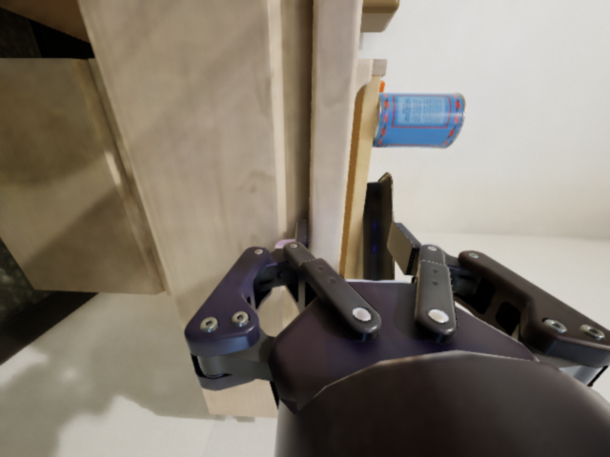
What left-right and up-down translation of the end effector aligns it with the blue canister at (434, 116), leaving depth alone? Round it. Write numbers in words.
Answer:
Right five inches, up three inches.
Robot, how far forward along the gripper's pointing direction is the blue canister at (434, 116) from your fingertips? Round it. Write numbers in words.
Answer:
Seven inches.
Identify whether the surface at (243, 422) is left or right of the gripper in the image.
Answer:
Left.
